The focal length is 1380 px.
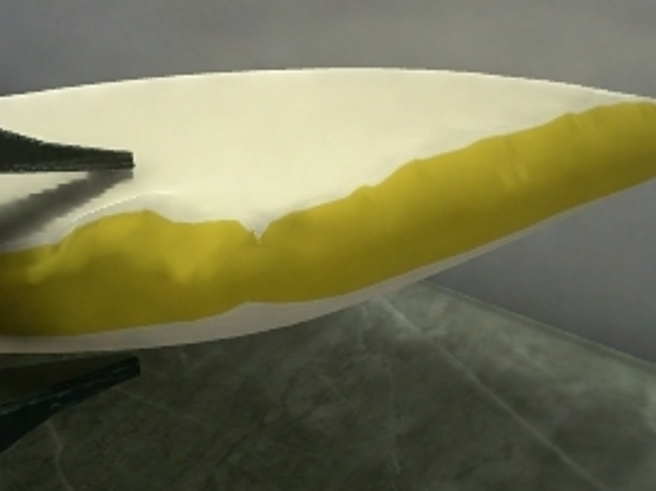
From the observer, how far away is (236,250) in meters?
0.36

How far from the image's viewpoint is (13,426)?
39.1cm

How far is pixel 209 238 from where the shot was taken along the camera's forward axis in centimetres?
36.2

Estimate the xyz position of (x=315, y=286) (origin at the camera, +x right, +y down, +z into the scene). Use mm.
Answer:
(-3, 11, 381)

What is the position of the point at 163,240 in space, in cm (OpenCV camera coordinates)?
(-4.3, -0.1, 36.1)

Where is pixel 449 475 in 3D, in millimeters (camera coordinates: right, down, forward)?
(60, 115, 687)

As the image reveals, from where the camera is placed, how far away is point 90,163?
0.41 meters

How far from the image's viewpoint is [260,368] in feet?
2.48

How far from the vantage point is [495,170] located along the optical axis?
1.490ft

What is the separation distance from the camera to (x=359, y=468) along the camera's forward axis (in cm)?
68.9

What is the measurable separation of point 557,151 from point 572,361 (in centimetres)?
30.0

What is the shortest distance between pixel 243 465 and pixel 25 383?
0.29 metres

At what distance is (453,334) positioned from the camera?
2.601 ft

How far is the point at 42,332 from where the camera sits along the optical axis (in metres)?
0.40

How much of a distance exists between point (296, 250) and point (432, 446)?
0.35 metres

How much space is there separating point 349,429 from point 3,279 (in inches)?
13.66
